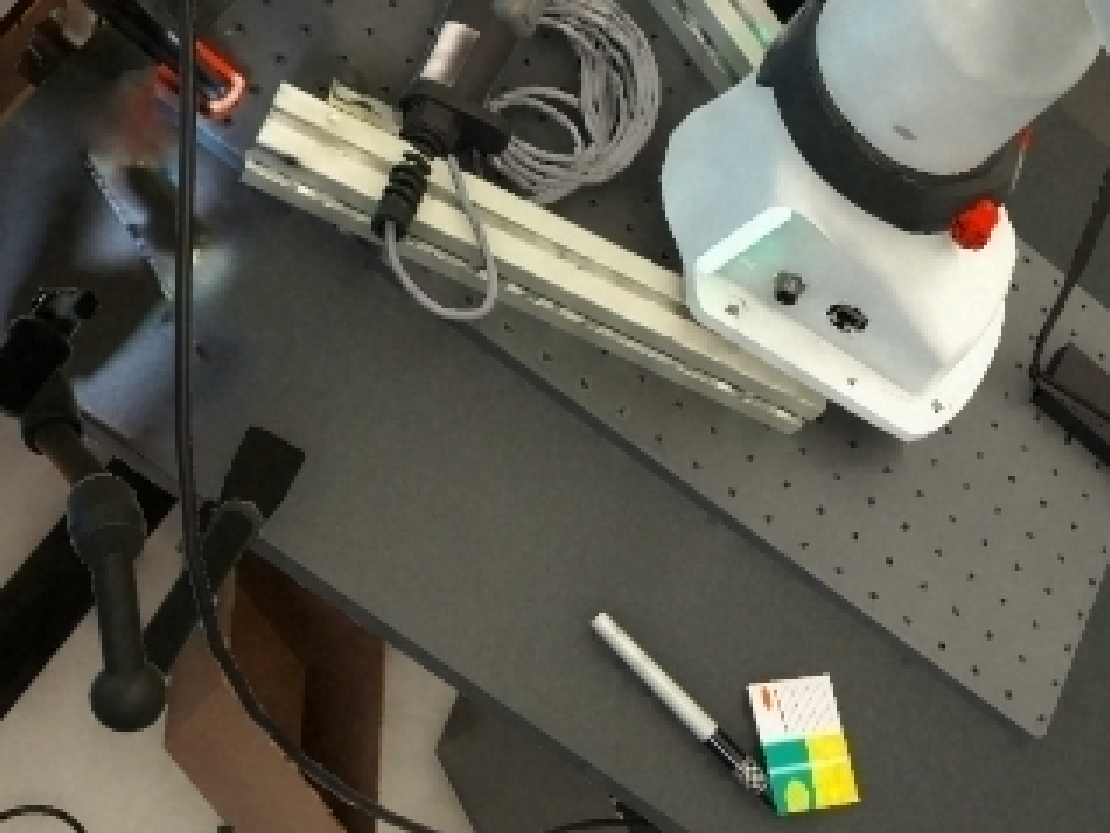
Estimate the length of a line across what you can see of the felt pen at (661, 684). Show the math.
Actual size ≈ 13.4 cm
Edge pixels: (593, 616), (773, 795)
Apparent size = √((773 - 593)² + (795 - 616)²) = 254 px
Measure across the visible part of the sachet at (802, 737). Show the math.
Actual size ≈ 7.0 cm
Edge pixels: (788, 679), (819, 808)
Apparent size = √((819 - 788)² + (808 - 679)²) = 133 px
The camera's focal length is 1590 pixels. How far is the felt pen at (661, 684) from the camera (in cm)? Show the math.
Distance from the camera = focal length · actual size / apparent size = 1590 · 13.4 / 254 = 83.9 cm
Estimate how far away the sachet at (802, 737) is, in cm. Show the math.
Distance from the camera = focal length · actual size / apparent size = 1590 · 7.0 / 133 = 83.7 cm
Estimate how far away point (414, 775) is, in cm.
150.9
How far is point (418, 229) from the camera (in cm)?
80.9
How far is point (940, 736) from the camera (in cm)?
90.4
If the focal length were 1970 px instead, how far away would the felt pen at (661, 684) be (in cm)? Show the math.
Distance from the camera = focal length · actual size / apparent size = 1970 · 13.4 / 254 = 103.9 cm
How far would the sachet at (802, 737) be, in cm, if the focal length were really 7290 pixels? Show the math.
Distance from the camera = focal length · actual size / apparent size = 7290 · 7.0 / 133 = 383.7 cm
